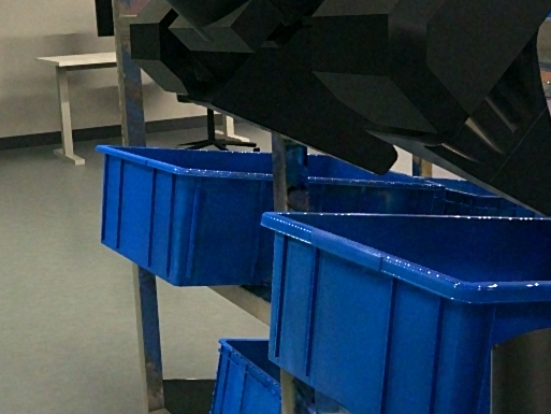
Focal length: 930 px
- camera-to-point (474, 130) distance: 23.8 cm
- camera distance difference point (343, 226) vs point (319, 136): 78.3 cm
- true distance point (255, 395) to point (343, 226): 74.1 cm
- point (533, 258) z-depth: 129.1 cm
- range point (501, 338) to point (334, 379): 20.7 cm
